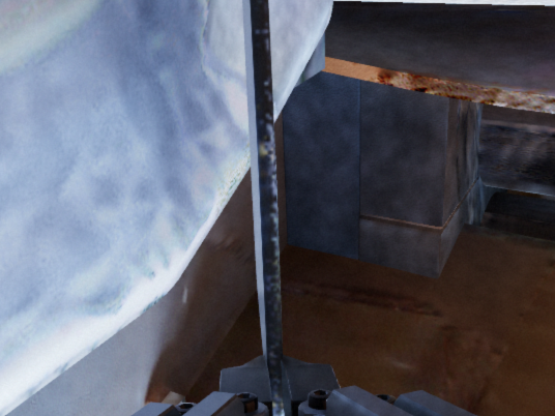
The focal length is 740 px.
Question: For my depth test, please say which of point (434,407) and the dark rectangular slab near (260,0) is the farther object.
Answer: the dark rectangular slab near (260,0)

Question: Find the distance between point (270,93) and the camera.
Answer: about 7.3 inches

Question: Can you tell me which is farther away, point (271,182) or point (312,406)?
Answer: point (271,182)

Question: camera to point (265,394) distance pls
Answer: about 6.8 inches

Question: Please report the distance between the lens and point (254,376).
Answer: about 7.3 inches

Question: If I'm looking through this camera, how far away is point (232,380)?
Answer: about 7.2 inches

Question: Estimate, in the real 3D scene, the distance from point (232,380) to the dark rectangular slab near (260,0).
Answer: about 3.7 inches

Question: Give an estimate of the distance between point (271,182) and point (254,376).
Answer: about 1.9 inches

